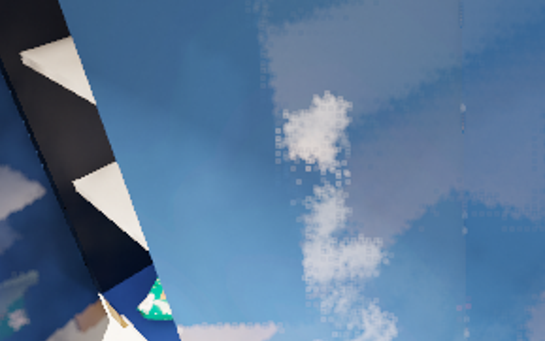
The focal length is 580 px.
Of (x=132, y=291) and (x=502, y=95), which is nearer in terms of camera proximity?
(x=502, y=95)

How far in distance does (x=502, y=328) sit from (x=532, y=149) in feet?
0.346

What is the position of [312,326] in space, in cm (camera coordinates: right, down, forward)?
(3.1, 11.9, 45.2)

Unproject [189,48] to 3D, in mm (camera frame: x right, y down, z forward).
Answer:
(-55, -83, 401)

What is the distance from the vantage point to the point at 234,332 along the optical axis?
0.608 m

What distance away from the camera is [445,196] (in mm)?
265

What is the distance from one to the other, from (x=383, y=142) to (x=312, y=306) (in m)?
0.192

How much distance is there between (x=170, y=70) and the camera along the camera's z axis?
0.441 meters

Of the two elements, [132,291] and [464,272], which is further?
[132,291]

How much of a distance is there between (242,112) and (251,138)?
1.9 cm

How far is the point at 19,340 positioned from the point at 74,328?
6.73 inches

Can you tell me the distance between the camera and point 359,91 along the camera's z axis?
0.280m

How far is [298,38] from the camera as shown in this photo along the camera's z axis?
0.981 ft

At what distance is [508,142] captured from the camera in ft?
0.722

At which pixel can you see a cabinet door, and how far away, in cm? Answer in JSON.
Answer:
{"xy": [214, 115], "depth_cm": 41.9}

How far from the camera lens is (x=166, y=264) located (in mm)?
689

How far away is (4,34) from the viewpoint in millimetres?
966
